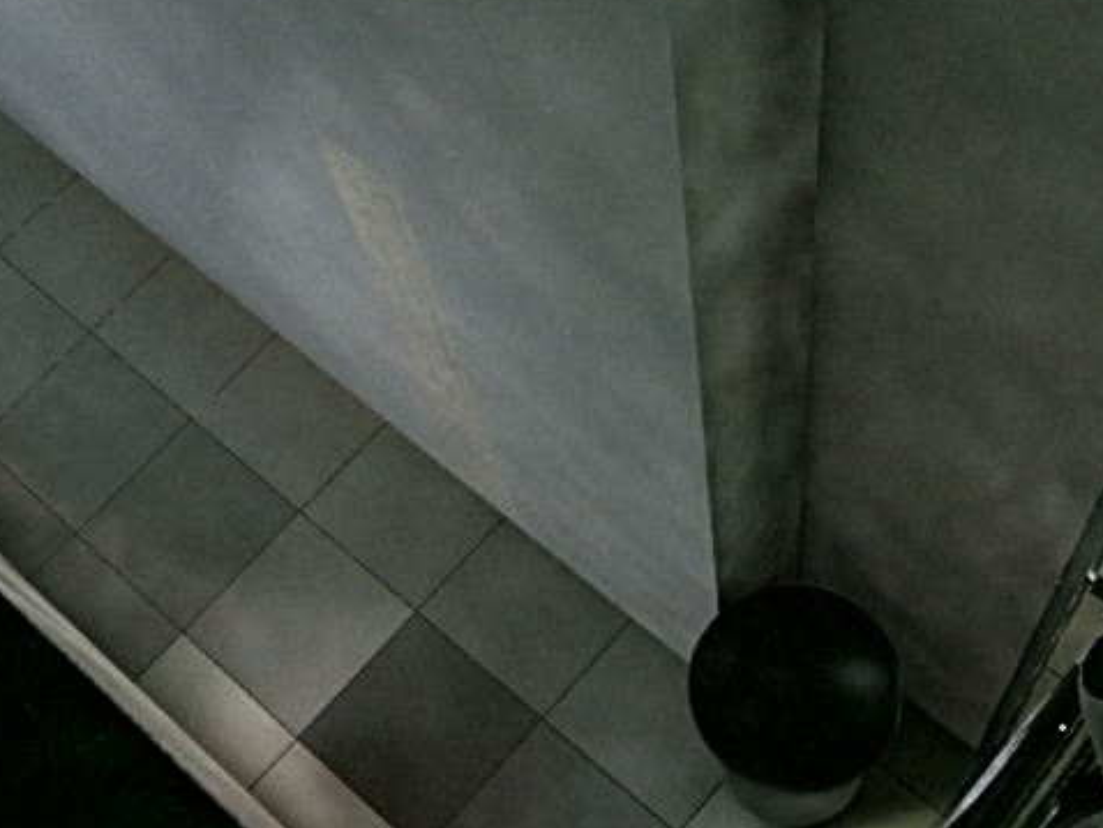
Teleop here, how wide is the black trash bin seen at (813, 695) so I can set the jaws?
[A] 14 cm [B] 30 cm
B
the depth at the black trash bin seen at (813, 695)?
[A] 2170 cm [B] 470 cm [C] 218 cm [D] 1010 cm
C
